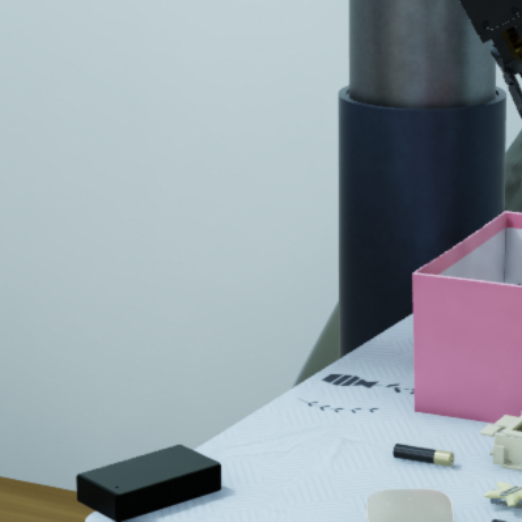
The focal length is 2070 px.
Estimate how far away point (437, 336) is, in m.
1.542
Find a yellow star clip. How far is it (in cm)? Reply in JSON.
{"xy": [505, 491], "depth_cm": 138.0}
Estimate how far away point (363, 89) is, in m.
1.883
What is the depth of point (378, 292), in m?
1.900
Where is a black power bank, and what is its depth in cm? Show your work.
Position in the image: (138, 496)
Endpoints: (81, 503), (219, 462)
Apparent size = sqrt((219 - 81)^2 + (503 - 462)^2) = 144 px
Physical size: about 9.6 cm
Depth = focal length * physical size / apparent size = 2070 * 9.6 / 144 = 138.0 cm
